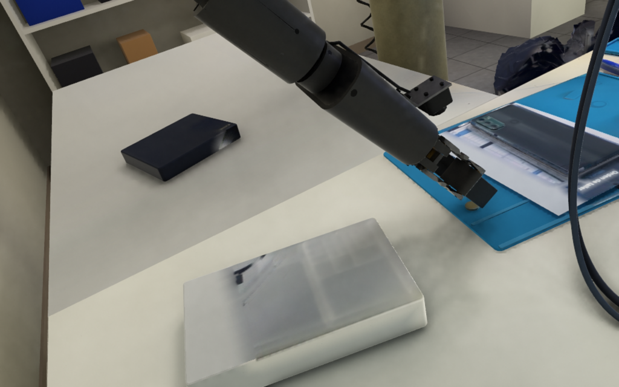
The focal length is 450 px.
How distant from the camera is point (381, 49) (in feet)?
3.358

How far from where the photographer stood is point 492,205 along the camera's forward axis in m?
0.466

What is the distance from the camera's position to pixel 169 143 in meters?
0.748

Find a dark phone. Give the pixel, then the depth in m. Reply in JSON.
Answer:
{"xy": [534, 130], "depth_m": 0.545}

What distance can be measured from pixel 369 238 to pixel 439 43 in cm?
72.1

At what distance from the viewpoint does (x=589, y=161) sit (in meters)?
0.469

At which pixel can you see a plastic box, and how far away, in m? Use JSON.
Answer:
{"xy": [339, 292], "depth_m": 0.374}

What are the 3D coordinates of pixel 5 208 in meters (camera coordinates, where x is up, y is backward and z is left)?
(-0.060, -1.754, 1.183)

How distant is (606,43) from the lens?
40.3 centimetres

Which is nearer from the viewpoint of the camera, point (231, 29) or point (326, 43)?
point (231, 29)

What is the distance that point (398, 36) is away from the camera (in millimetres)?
971

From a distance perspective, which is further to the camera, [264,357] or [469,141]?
[469,141]

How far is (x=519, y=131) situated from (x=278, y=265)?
0.344 metres

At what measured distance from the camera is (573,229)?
0.365 m

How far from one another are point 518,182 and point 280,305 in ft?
0.942

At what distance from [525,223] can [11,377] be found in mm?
1352

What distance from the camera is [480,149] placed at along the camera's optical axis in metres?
0.551

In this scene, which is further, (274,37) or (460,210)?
(460,210)

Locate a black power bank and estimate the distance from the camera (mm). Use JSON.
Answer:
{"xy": [171, 143], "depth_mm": 744}

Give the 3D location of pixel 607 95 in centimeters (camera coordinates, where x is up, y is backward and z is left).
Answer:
(12.9, -59.2, -39.1)
